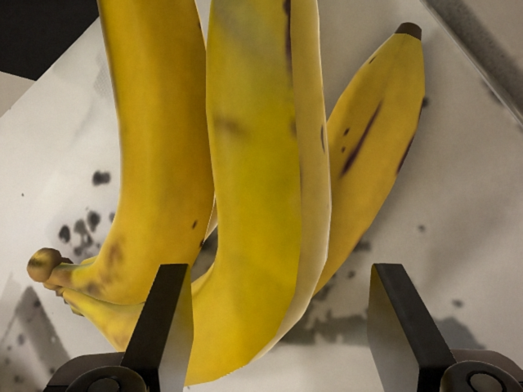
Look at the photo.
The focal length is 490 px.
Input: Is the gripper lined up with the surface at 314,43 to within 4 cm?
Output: no
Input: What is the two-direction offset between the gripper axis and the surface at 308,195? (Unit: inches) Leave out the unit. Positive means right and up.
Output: [0.3, 0.7]
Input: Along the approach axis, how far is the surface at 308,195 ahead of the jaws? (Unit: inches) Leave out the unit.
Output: 0.9
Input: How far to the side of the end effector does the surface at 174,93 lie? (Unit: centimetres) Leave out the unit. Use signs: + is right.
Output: -3.3
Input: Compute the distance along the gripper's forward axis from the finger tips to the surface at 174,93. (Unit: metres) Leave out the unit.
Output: 0.057
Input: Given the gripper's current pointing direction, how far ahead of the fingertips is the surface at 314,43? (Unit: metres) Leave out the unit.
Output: 0.038
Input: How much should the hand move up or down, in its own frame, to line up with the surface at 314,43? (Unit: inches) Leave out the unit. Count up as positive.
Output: 2.2
